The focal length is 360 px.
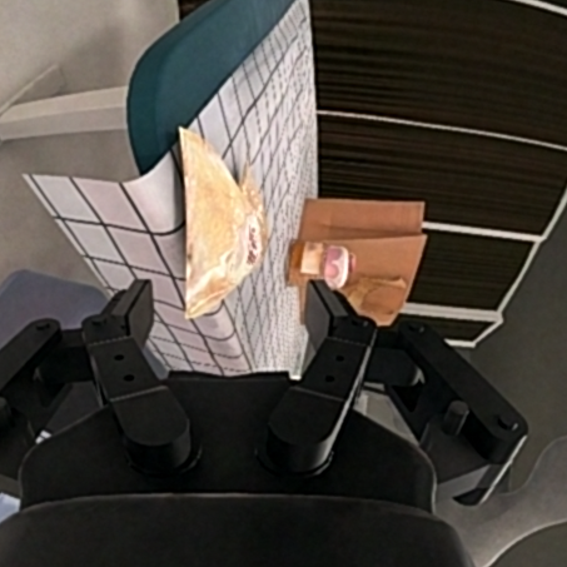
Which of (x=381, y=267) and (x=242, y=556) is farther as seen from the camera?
(x=381, y=267)

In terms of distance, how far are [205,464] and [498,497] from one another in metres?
0.474

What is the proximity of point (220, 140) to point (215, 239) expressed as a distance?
0.259 ft

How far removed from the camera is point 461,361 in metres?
0.094

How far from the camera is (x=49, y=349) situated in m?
0.089

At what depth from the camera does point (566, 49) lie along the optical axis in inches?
29.19

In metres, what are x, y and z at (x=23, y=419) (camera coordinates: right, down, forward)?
(-0.060, 0.036, 0.067)

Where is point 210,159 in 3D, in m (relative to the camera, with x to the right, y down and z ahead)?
(-0.041, -0.071, 0.194)

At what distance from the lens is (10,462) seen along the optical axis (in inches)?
2.14

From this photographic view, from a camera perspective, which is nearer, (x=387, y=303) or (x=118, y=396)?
(x=118, y=396)

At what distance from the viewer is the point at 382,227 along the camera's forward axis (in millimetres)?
745

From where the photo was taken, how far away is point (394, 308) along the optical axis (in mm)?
888

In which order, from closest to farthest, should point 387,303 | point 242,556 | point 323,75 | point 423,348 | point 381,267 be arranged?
1. point 242,556
2. point 423,348
3. point 381,267
4. point 387,303
5. point 323,75

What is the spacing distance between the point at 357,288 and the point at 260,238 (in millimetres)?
580

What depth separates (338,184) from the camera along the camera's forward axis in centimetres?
135.9

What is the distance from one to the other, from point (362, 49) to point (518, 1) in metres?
0.563

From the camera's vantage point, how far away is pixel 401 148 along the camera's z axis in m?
1.171
